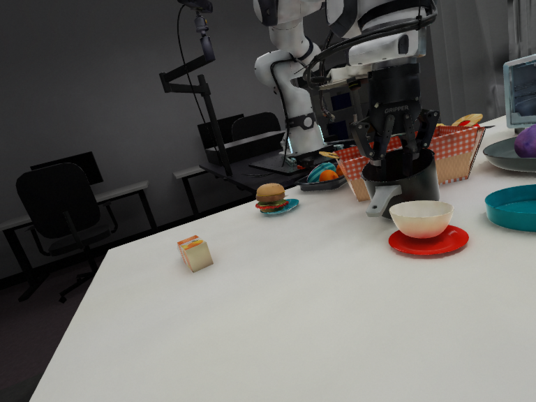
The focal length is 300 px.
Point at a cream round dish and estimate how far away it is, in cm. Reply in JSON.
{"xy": [417, 220], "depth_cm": 38.6}
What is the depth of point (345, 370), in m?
0.25
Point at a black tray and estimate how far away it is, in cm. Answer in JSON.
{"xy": [303, 186], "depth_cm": 85.5}
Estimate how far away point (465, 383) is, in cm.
21.1
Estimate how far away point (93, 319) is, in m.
0.45
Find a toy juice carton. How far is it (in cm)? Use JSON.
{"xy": [200, 253], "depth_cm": 51.7}
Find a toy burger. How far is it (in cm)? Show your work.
Position in the image: (271, 203)
Opposite edges: (256, 197), (284, 197)
Span in the image = 284 − 256 = 28 px
True span ≈ 6.6 cm
Distance = focal length × true span / span in the image = 300 × 6.6 / 28 = 70.7 cm
